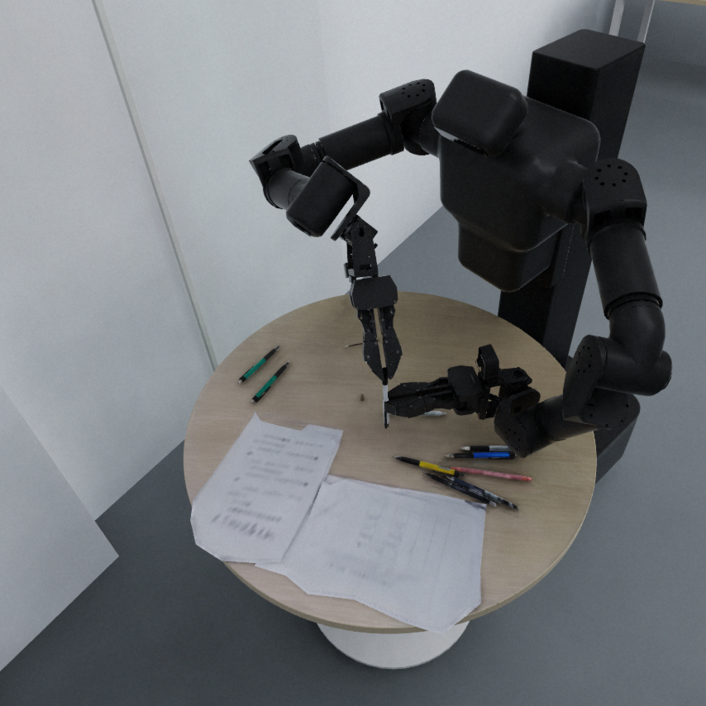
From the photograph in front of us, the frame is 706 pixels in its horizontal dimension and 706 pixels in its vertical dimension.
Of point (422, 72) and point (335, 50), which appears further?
point (422, 72)

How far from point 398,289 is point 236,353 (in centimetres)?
140.2

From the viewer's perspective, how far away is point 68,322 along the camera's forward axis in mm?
1673

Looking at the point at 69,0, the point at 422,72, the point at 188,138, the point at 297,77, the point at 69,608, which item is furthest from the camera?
the point at 422,72

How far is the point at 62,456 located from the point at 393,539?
117.2 centimetres

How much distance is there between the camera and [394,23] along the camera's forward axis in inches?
90.20

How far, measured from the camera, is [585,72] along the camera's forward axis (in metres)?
1.135

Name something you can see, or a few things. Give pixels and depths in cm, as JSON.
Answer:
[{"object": "printed sheet", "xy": [268, 474], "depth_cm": 125.1}]

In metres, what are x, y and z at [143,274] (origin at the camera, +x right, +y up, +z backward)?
(-0.615, 0.233, -1.812)

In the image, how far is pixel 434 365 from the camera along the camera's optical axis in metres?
1.437

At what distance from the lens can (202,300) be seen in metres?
2.061

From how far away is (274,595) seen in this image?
3.549 feet

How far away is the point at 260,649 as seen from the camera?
1753 millimetres

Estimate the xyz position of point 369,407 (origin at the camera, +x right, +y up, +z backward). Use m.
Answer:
(0.035, -0.119, -1.360)

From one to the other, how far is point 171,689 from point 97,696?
0.648 feet

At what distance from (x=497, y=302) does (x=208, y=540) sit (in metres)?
1.857

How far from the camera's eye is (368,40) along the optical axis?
2.206 meters

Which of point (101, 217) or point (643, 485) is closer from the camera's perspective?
point (101, 217)
